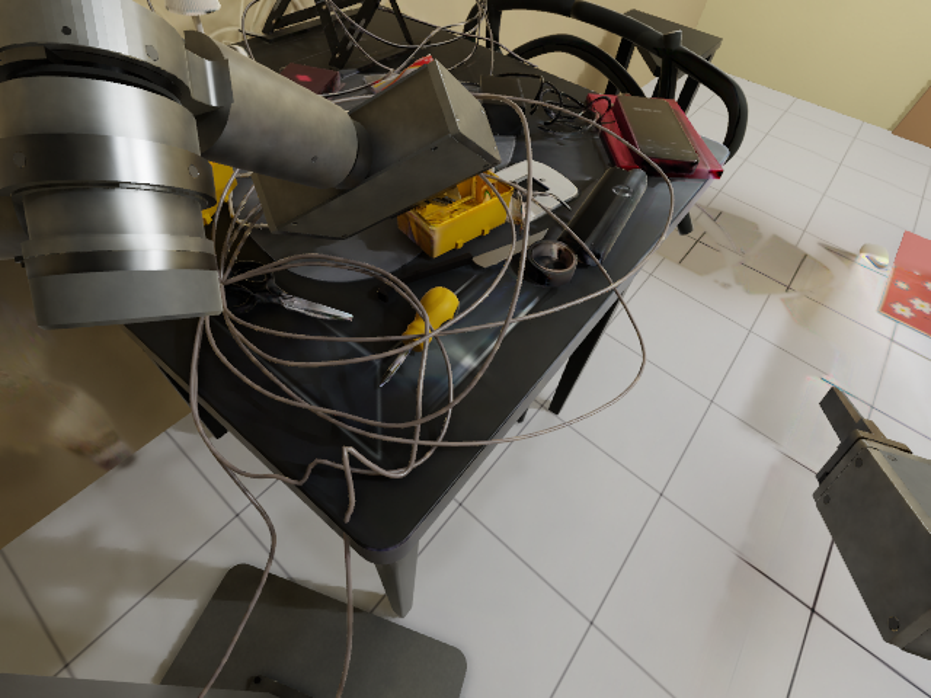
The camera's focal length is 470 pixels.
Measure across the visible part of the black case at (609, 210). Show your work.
True size ≈ 5.0 cm
Endpoints: (587, 197), (626, 220)
Size in the image = √((626 - 587)² + (220 - 197)²) = 45 px
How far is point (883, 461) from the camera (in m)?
0.221
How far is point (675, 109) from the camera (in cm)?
67.6
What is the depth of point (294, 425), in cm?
33.9
